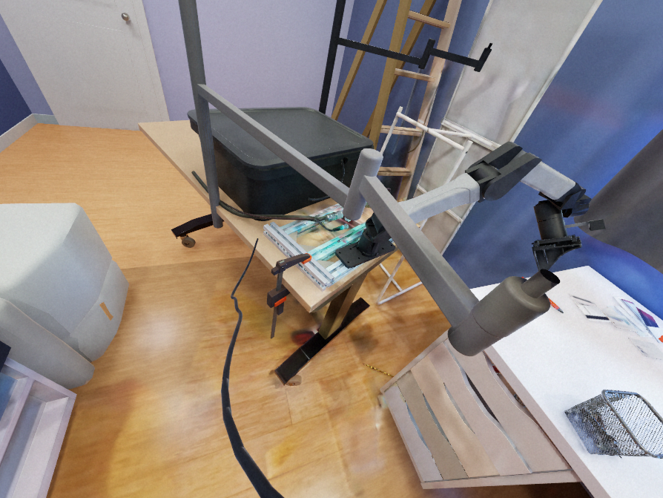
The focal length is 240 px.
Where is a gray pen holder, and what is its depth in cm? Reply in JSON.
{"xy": [580, 431], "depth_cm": 48.2}
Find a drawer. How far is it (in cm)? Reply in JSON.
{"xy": [452, 425], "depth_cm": 76.7}
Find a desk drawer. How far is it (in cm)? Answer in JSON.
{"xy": [443, 355], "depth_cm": 76.5}
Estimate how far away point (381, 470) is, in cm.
95.7
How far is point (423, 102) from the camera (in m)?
1.59
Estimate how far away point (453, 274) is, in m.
0.19
